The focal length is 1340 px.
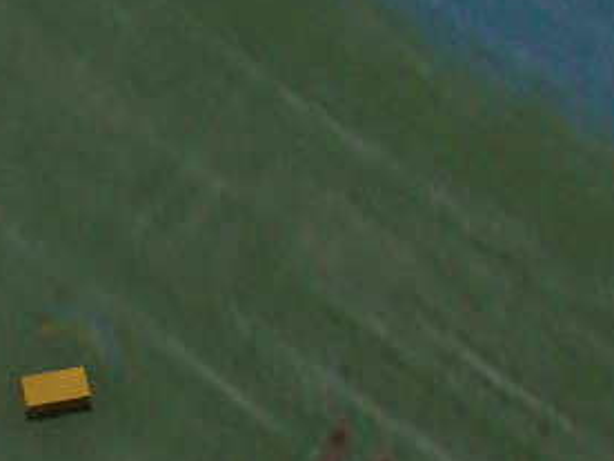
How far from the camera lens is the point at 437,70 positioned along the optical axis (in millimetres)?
218

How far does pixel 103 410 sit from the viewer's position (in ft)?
0.56

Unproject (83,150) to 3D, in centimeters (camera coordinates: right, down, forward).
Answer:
(-3.2, -1.1, 18.9)

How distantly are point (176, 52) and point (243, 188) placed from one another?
25 mm

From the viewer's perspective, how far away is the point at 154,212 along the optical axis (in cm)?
18.8

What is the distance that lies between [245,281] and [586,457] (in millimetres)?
54

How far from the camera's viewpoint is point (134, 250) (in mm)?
184

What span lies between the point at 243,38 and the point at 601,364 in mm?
73

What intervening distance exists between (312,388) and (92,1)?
2.71 inches

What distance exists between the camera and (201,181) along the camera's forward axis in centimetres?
19.3

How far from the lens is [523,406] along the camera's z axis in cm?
19.2

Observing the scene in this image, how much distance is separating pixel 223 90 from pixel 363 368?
4.8cm

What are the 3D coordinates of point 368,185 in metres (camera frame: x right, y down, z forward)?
(0.009, -0.007, 0.202)

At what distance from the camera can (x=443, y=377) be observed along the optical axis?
0.19m

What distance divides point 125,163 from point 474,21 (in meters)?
0.07

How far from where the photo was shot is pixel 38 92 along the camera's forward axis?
0.19 m

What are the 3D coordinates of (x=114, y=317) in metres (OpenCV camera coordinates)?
(-0.026, 0.012, 0.178)

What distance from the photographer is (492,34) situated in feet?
0.74
